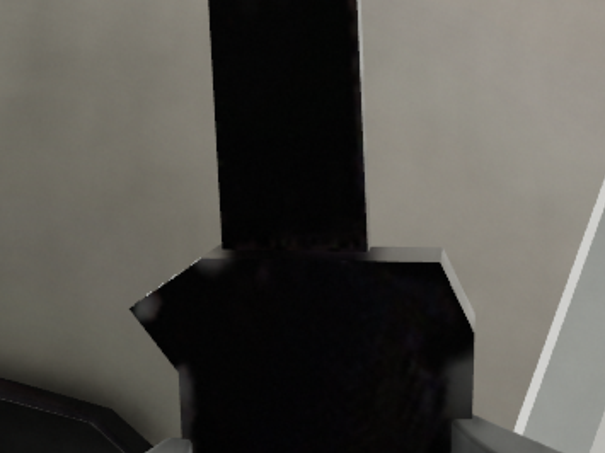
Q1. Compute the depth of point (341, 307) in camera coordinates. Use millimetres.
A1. 123 mm

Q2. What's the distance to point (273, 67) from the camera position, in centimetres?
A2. 12.7 cm

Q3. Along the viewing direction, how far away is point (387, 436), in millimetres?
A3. 124 mm

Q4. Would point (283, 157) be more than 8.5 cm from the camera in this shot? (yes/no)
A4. yes

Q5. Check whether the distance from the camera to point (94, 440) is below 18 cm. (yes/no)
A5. no

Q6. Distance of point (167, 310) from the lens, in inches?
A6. 4.9 in

